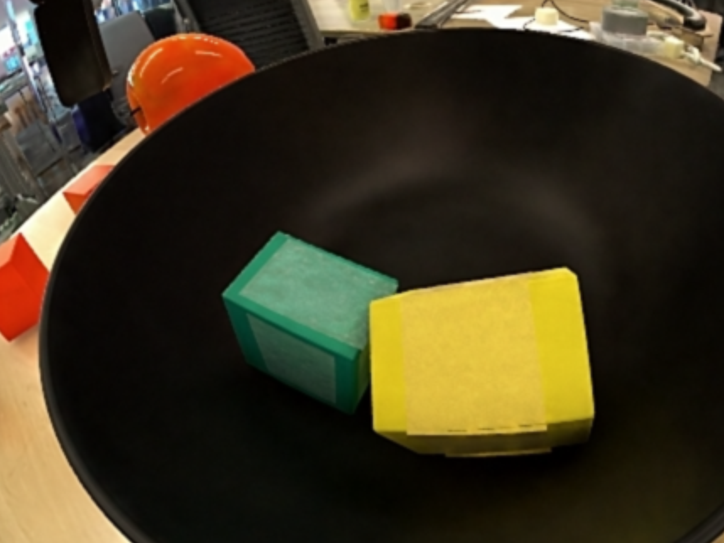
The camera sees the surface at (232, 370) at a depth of 11.0 centimetres.
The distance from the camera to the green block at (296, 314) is 8.6 centimetres.
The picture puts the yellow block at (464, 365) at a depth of 6.8 centimetres.
